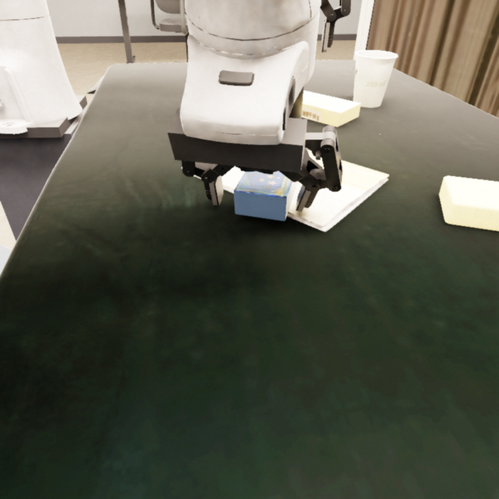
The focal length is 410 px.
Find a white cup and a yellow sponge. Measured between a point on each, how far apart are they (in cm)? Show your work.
White cup: pixel (375, 68), depth: about 70.4 cm
Yellow sponge: pixel (483, 203), depth: about 40.7 cm
Gap across the image: about 26.8 cm
Depth gap = 70.4 - 40.7 = 29.7 cm
Straight-line distance = sqrt(gap across the image^2 + depth gap^2) = sqrt(26.8^2 + 29.7^2) = 40.0 cm
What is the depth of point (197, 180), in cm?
49.4
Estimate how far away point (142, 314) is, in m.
0.309
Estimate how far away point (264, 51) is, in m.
0.247
